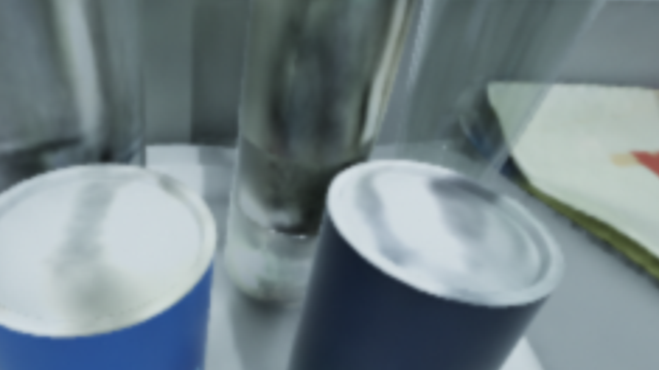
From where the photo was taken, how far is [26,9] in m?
0.07

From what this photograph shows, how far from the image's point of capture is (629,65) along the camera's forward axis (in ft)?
1.30

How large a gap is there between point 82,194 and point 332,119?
7.8 cm

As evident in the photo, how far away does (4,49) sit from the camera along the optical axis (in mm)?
66

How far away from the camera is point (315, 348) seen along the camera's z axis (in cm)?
9.6

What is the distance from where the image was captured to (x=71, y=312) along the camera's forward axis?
0.06m

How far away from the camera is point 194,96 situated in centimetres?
23.1

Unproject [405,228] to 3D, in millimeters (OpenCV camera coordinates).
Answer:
(12, 8, 90)

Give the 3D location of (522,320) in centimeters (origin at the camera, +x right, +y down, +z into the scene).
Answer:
(2.8, 2.1, 8.2)

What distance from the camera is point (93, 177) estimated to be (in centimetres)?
7.9

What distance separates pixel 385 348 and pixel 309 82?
7.5cm

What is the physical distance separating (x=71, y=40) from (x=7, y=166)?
3.1 centimetres

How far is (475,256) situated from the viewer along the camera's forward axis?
3.45 inches

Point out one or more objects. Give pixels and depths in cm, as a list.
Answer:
- clear drinking glass (489,46): 22.1 cm
- small dark shaker (450,304): 7.5 cm
- blue small shaker (77,259): 6.3 cm
